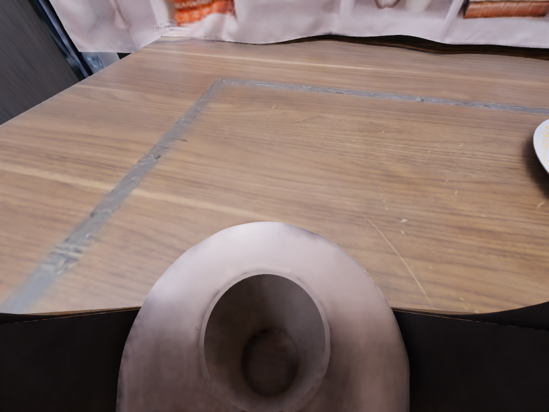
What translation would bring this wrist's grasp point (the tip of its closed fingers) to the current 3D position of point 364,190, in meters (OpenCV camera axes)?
(0.087, -0.064, 0.101)

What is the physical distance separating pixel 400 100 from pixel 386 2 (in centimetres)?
24.0

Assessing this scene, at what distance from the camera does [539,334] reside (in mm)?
30

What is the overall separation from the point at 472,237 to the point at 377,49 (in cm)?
43.8

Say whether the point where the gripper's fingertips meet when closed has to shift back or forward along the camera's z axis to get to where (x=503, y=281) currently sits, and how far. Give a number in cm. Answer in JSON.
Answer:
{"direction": "forward", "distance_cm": 4.8}

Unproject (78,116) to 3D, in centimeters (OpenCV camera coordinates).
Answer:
(-25.0, -11.4, 28.3)

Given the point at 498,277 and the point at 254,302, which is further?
the point at 498,277

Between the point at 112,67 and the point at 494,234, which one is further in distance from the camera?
the point at 112,67

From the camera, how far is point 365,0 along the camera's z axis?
41.0 centimetres

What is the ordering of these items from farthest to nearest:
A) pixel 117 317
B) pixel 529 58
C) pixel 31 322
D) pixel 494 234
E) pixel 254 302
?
1. pixel 529 58
2. pixel 494 234
3. pixel 254 302
4. pixel 117 317
5. pixel 31 322

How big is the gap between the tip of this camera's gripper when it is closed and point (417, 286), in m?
0.111

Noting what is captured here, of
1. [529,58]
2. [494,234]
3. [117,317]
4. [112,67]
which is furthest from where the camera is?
[529,58]

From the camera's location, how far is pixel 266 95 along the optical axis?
1.050ft

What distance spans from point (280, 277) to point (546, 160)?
305 mm

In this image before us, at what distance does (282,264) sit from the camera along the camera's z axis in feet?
0.225

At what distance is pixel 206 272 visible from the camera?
0.220ft

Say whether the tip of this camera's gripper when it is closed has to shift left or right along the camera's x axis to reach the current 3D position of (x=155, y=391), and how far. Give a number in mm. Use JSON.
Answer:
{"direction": "left", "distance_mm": 22}

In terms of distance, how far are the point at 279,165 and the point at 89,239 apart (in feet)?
0.561

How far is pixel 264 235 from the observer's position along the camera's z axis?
0.075 m

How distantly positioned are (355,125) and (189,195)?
0.210 meters

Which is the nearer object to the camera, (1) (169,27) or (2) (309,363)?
(2) (309,363)

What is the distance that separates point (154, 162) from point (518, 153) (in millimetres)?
387

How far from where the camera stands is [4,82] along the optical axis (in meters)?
1.165

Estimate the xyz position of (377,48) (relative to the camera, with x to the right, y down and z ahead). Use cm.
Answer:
(20.9, -32.0, 44.9)

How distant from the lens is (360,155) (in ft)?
0.772

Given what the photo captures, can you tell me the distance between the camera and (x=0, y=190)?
20.3 cm

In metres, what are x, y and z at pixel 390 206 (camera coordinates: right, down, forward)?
(0.100, 0.000, 0.193)
